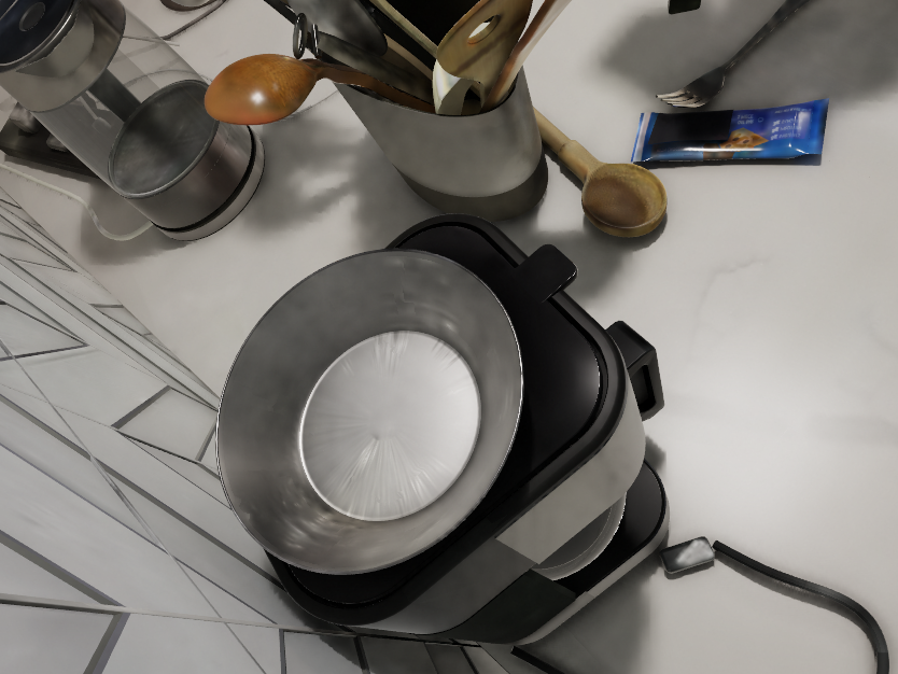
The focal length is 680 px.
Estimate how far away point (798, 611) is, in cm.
42.5
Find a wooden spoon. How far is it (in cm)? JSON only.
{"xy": [628, 194], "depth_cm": 55.9}
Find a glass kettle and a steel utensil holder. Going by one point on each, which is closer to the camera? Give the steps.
Glass kettle: at (98, 81), depth ~ 59.6 cm
Steel utensil holder: at (478, 173), depth ~ 54.1 cm
Compare the depths: 54.1 < 59.6
Answer: steel utensil holder
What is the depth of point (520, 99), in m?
0.49
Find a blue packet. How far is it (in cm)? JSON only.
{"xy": [721, 134], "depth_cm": 53.7}
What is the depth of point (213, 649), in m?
0.22
